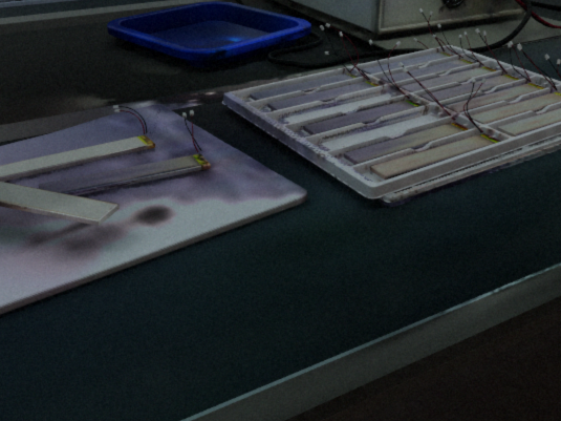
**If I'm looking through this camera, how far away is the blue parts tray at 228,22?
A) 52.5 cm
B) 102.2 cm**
B

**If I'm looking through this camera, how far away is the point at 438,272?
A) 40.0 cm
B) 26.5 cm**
A

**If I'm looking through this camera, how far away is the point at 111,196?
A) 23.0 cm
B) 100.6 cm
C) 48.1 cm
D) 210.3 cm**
C

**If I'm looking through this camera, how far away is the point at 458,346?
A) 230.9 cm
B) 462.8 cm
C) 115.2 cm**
C

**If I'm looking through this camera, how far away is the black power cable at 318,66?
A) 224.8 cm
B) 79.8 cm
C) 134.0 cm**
B

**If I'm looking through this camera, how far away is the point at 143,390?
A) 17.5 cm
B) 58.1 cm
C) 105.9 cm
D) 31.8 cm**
D

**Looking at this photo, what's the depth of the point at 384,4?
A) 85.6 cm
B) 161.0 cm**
A

